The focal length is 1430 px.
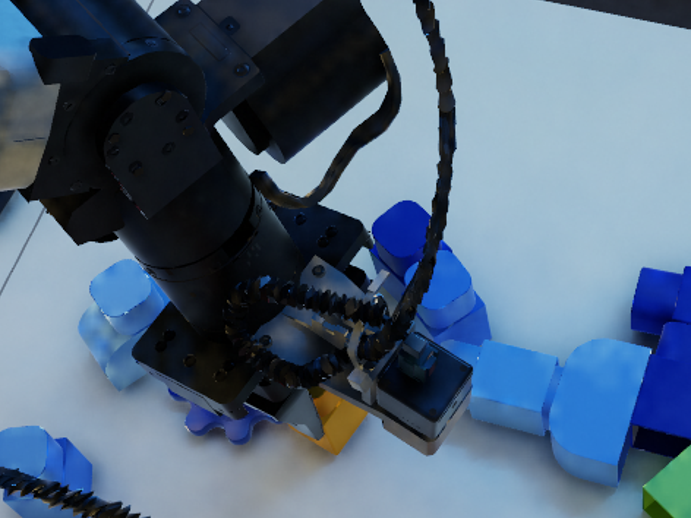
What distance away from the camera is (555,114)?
2.588 feet

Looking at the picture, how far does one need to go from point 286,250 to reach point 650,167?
0.25 meters

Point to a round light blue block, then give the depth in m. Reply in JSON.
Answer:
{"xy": [603, 373], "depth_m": 0.675}

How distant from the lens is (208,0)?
545mm

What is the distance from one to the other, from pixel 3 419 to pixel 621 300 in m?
0.33

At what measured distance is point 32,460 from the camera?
26.65 inches

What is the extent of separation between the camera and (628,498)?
0.68 metres

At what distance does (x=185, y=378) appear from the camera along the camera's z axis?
609 mm

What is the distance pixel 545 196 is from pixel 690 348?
13.1 centimetres

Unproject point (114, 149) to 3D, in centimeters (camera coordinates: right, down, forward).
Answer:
(-7.6, -3.6, 47.9)

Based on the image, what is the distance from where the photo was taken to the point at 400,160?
79.2 cm

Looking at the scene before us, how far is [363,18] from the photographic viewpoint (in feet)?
1.81

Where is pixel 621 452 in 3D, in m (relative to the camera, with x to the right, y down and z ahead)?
(0.134, 0.094, 0.685)

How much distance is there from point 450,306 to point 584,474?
104mm

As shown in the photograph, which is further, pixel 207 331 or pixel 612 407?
pixel 612 407

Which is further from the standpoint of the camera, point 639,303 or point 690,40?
point 690,40

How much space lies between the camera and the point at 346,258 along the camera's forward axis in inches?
24.35

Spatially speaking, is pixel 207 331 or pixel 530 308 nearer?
pixel 207 331
